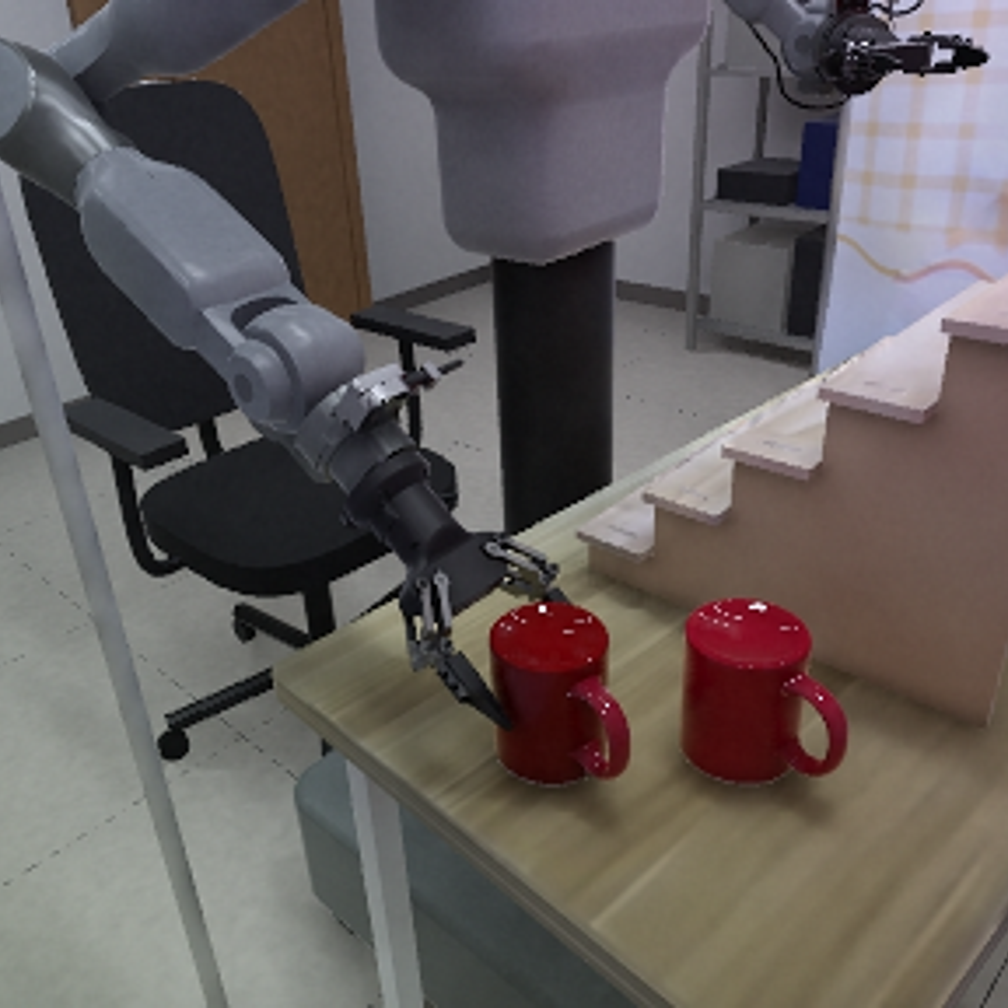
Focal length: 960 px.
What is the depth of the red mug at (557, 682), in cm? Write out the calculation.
Physical size ~ 11.9 cm
Endpoints: (553, 602), (564, 783)
Size in pixels = sqrt((564 - 553)**2 + (783 - 602)**2) = 181 px
Distance from the camera = focal length * physical size / size in pixels = 960 * 11.9 / 181 = 63.1 cm
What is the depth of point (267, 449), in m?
1.811
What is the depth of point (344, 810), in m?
1.303
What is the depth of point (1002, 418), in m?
0.576
